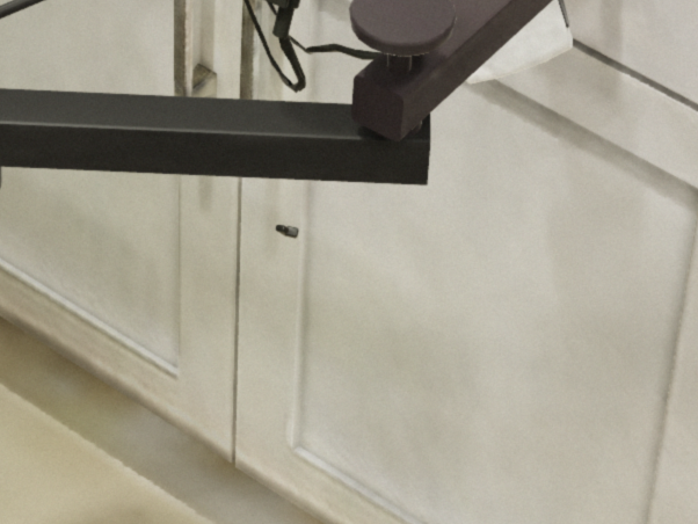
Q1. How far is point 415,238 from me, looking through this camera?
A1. 2.17 metres

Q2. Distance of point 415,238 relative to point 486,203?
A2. 0.09 metres

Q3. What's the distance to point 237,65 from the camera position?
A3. 2.19 metres

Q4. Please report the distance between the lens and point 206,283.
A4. 2.35 metres

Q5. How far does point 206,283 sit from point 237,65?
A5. 0.23 metres

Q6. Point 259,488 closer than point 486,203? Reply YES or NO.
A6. NO

